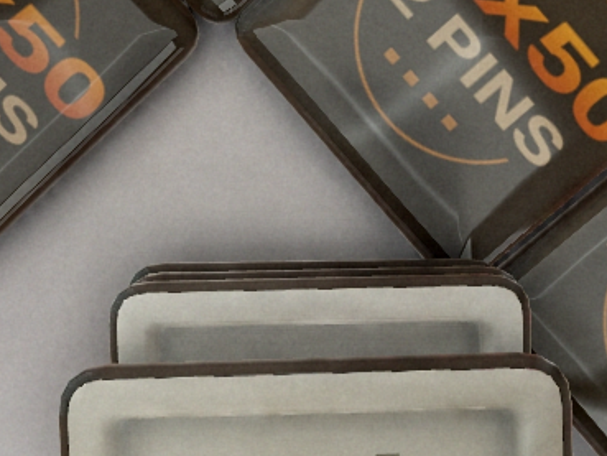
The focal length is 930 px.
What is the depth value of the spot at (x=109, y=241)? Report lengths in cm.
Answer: 13.6 centimeters.
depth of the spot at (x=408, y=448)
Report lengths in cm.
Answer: 9.3 centimeters.
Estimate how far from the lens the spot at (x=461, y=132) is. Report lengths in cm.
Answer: 12.8 centimeters.
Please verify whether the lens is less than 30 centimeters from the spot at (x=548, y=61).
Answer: Yes.
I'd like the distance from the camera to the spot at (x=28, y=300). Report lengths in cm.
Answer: 13.6 centimeters.
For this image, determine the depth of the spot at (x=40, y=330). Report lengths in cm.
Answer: 13.7 centimeters.
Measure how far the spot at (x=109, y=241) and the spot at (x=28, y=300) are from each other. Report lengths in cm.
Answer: 1.5 centimeters.
